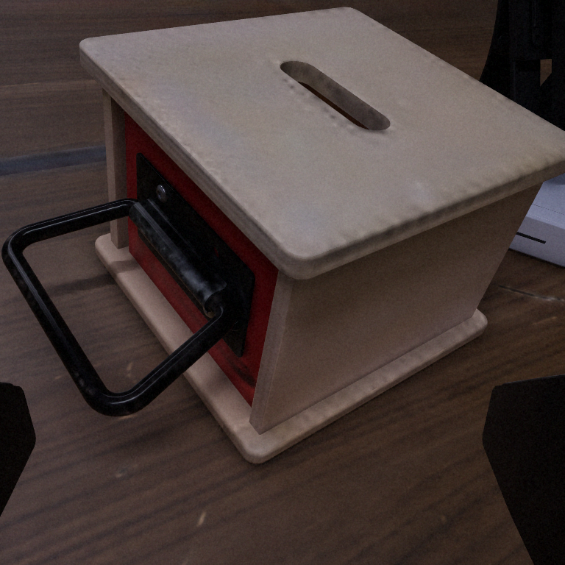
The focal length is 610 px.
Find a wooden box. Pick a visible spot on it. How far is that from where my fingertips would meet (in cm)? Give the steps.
Where the fingertips would meet: pixel (258, 411), depth ≈ 9.6 cm
Wooden box: pixel (430, 155), depth ≈ 21.7 cm
Forward = object depth − fingertip depth = 21.7 − 9.6 = 12.1 cm
Right of the fingertips ≈ 5.6 cm
Down from the fingertips ≈ -6.6 cm
Distance = √(forward² + right² + down²) = √(12.1² + 5.6² + (-6.6)²) = 14.9 cm
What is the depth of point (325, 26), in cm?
29.2
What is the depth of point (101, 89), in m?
0.441
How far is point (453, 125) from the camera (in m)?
0.237
